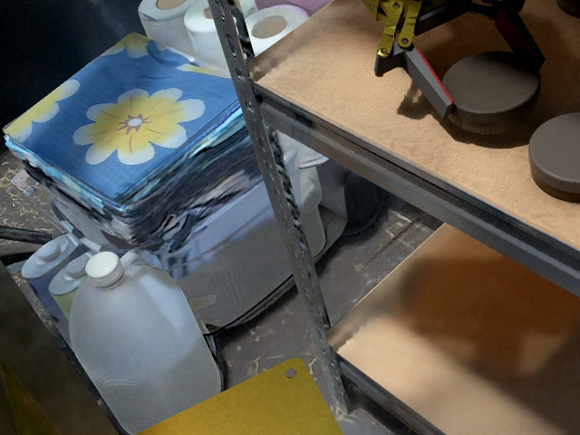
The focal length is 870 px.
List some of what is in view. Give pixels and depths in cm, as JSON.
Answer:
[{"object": "folded sheet", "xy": [91, 142], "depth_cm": 116.3}]

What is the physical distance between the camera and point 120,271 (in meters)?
1.131

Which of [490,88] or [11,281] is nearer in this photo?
[11,281]

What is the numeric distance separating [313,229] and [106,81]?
1.362ft

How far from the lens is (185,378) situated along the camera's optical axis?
122.2 cm

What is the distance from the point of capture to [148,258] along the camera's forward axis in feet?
3.891

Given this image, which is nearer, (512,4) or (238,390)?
(512,4)

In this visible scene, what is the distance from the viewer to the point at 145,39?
4.339 ft

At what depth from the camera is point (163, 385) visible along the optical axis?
120.0cm

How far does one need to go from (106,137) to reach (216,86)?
0.164 meters

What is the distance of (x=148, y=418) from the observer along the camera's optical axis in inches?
48.87

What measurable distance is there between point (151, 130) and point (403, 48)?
20.66 inches

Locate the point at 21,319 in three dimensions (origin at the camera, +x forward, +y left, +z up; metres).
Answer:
(0.493, 0.152, -0.058)

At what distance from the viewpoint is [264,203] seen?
128.4 centimetres

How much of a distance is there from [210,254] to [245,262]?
83mm

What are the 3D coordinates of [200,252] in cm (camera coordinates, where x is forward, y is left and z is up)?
(125.0, 12.8, -5.0)

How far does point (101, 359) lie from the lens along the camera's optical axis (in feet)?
3.774

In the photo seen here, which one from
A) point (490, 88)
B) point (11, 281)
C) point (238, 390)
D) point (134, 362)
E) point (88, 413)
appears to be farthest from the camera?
point (134, 362)
